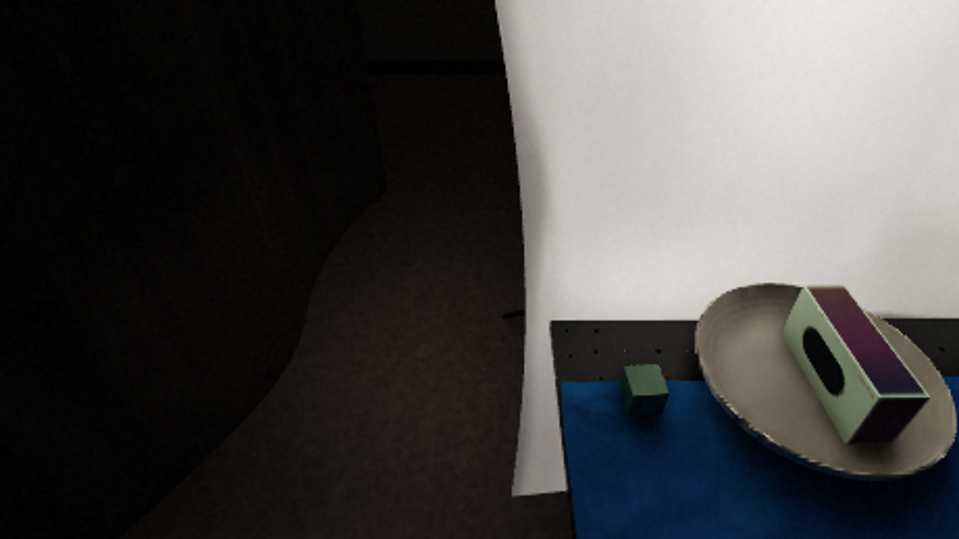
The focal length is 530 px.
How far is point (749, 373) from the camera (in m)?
0.475
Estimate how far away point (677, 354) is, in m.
0.499
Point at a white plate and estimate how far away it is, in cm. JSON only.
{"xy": [739, 379], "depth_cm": 47.0}
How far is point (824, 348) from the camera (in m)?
0.444
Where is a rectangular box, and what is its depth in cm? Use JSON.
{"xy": [828, 354], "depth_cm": 43.9}
